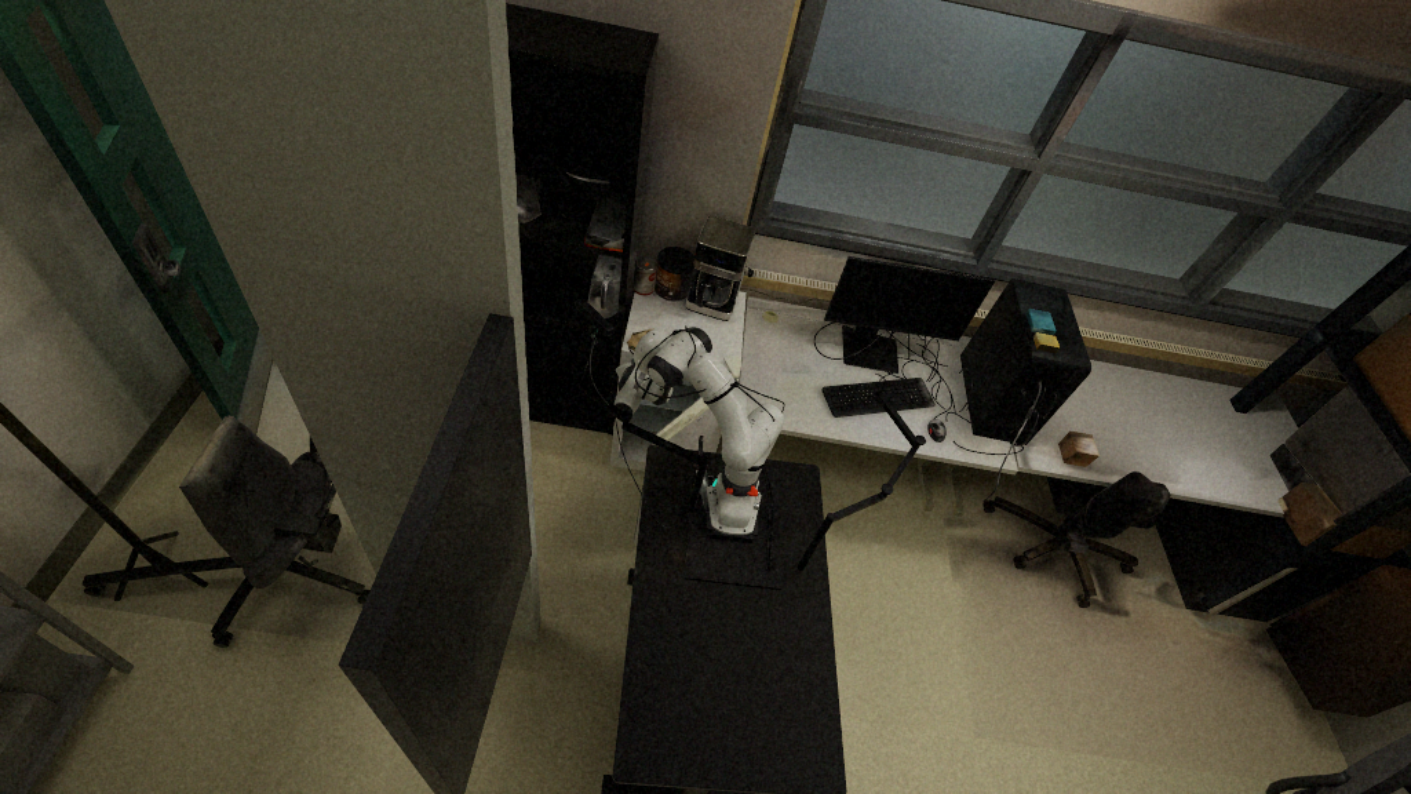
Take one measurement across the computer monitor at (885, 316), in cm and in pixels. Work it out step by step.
True size ≈ 60.3 cm
Edges: (828, 307), (965, 329)
Size in pixels = sqrt((965 - 828)^2 + (329 - 307)^2) = 139 px
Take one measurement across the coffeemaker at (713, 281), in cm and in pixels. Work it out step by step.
True size ≈ 40.4 cm
Edges: (704, 315), (730, 220)
Size in pixels = sqrt((730 - 704)^2 + (315 - 220)^2) = 98 px
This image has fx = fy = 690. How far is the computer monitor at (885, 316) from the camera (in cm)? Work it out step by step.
Distance from the camera = focal length * true size / size in pixels = 690 * 60.3 / 139 = 299.3 cm
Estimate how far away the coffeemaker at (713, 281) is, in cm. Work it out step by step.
Distance from the camera = focal length * true size / size in pixels = 690 * 40.4 / 98 = 284.4 cm
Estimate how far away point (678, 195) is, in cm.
276.6
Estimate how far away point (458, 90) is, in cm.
103.7
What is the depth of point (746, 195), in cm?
273.7
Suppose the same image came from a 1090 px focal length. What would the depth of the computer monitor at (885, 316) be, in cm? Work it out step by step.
Distance from the camera = focal length * true size / size in pixels = 1090 * 60.3 / 139 = 472.9 cm
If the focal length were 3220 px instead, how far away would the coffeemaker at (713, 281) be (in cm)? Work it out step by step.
Distance from the camera = focal length * true size / size in pixels = 3220 * 40.4 / 98 = 1327.4 cm
